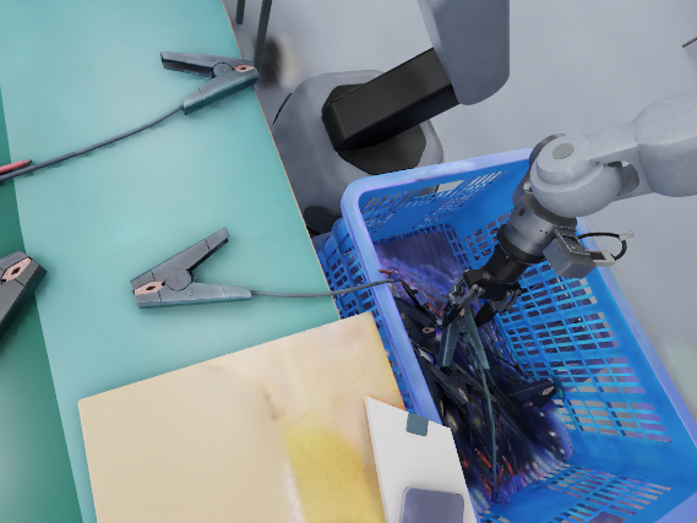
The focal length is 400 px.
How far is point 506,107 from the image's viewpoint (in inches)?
75.06

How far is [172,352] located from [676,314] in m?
2.18

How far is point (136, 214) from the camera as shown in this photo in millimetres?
440

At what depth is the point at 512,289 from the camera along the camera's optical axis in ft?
2.01

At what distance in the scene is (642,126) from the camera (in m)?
0.42

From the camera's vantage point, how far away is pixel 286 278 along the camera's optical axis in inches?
18.85

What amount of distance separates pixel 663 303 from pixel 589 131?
34.91 inches

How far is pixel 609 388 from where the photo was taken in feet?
5.18

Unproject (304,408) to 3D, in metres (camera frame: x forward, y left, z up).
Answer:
(0.417, 0.048, -0.154)

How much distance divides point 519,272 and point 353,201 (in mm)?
258

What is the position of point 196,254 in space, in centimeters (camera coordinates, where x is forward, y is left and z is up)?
(42.9, 16.9, 0.8)

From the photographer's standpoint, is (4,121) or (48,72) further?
(48,72)

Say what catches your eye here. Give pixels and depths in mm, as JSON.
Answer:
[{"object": "blue plastic crate", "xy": [695, 489], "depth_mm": 638}, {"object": "board", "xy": [164, 439], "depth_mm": 364}, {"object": "cable clamp", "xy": [212, 92], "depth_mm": 500}]

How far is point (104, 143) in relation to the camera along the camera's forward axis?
44.7 cm

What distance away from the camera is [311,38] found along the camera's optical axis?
1.62 m

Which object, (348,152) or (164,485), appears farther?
(348,152)

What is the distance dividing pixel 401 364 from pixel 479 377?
378 millimetres

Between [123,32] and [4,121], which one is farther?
[123,32]
